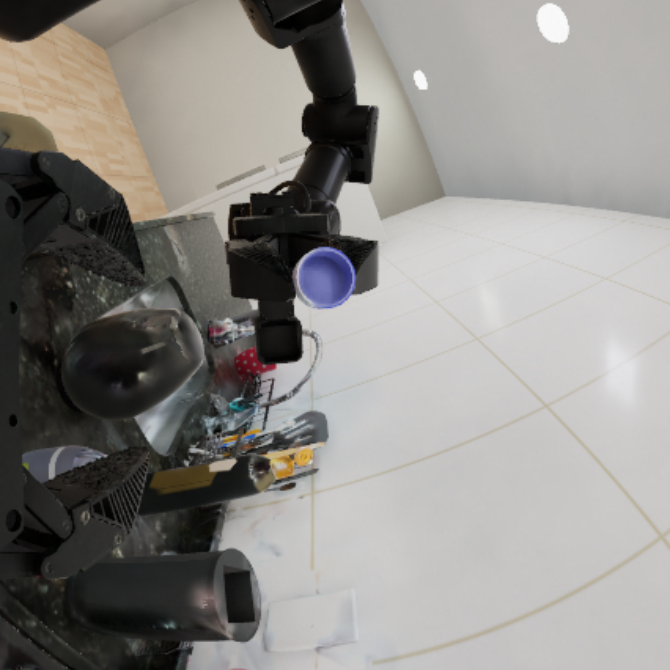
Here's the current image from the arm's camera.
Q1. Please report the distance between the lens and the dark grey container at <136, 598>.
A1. approximately 11.3 inches

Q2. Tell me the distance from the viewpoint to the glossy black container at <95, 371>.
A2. approximately 15.1 inches

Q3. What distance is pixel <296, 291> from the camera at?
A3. approximately 7.5 inches

